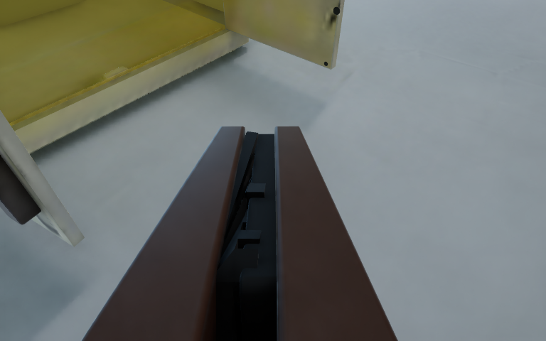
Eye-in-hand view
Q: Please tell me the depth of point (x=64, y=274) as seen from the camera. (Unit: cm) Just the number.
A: 20.9
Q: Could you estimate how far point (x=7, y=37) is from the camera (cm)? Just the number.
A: 35.5
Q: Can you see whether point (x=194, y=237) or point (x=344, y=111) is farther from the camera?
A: point (x=344, y=111)
